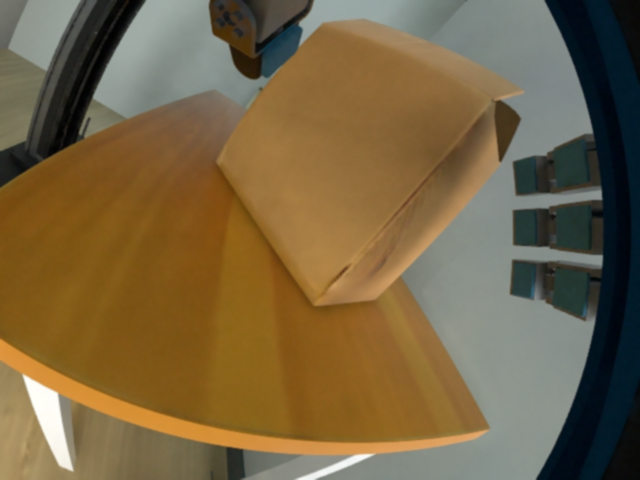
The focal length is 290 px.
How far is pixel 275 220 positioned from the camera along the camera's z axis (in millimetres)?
269

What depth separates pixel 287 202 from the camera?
263 millimetres

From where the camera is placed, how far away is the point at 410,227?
23.2 cm

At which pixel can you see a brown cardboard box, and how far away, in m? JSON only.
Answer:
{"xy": [378, 99], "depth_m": 0.220}

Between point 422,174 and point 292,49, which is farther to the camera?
point 422,174

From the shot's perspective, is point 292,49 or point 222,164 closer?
point 292,49

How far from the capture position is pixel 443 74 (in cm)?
18.9

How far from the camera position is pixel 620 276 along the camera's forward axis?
34 millimetres

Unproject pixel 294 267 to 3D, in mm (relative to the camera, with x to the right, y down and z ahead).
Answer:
(-22, 24, 251)

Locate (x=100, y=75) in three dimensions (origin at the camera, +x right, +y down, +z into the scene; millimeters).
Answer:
(-581, -435, 512)

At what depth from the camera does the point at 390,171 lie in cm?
20.9

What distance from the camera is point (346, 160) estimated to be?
0.759 ft

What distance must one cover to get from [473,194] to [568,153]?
0.568 ft

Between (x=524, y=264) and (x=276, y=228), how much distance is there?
0.688ft

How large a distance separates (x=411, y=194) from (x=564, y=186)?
0.352 feet

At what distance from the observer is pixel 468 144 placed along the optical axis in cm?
18.7

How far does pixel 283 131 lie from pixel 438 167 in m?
0.161

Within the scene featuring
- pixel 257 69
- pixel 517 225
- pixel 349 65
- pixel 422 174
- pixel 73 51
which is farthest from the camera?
pixel 73 51
